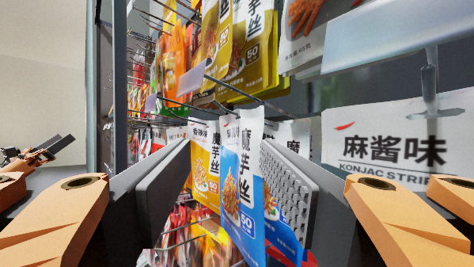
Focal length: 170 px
Judging by the wrist camera, the tool tip reaches alignment with the surface at 412,104 by moving up.
Judging by the wrist camera, the tool tip reaches alignment with the surface at 250,184 by moving down.
In the left-right direction, the surface at 250,184 is displaced from the claw by 3.7 cm to the right.
